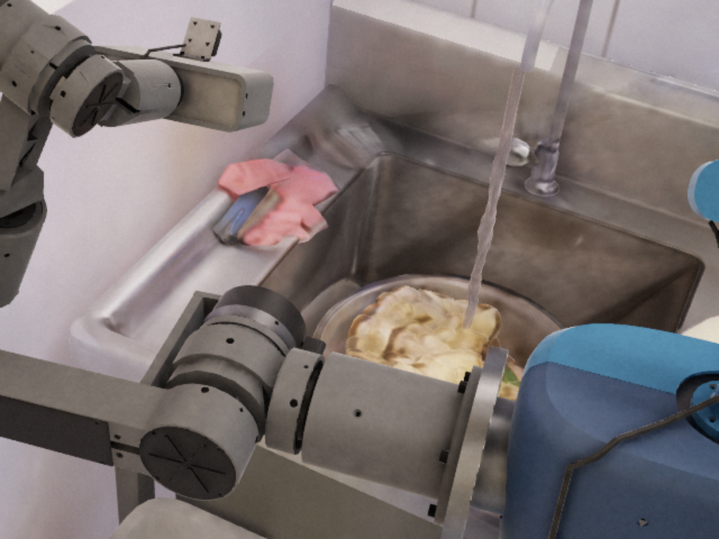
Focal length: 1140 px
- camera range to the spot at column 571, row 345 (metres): 0.9
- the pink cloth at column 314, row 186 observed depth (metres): 1.6
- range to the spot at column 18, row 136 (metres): 0.8
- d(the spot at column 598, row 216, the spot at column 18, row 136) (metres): 1.0
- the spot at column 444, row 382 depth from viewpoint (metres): 0.9
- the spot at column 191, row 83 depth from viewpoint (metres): 0.9
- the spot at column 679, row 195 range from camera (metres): 1.6
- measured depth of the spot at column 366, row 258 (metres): 1.8
